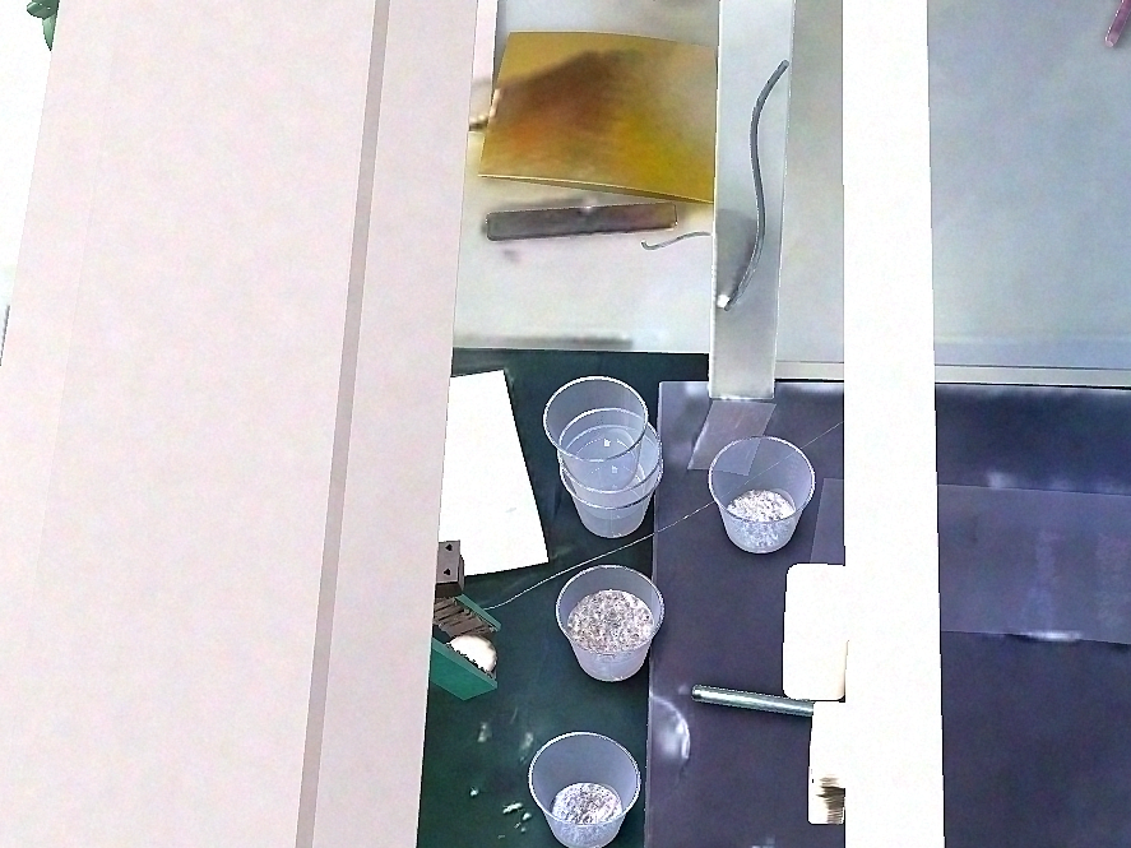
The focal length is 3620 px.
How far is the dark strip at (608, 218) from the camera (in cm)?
240.1
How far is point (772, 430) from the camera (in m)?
2.260
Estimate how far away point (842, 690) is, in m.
1.789
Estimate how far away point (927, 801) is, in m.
1.646
